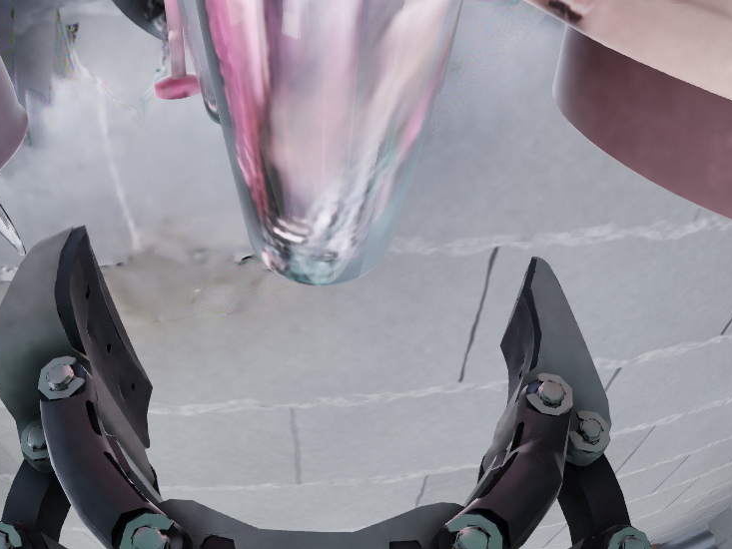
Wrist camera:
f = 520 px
- The drinking glass at x=330, y=97 — depth (centimeters)? Round it. Just the number.
= 10
- Pixel x=112, y=418 — depth (centimeters)? Round it. Just the number.
= 8
- Pixel x=575, y=518 — depth (centimeters)? Round it. Just the number.
= 9
- Pixel x=606, y=135 — depth (centimeters)? Round it. Just the number.
= 19
- Pixel x=75, y=438 — depth (centimeters)? Round it. Just the number.
= 7
- Pixel x=560, y=64 — depth (centimeters)? Round it. Just the number.
= 22
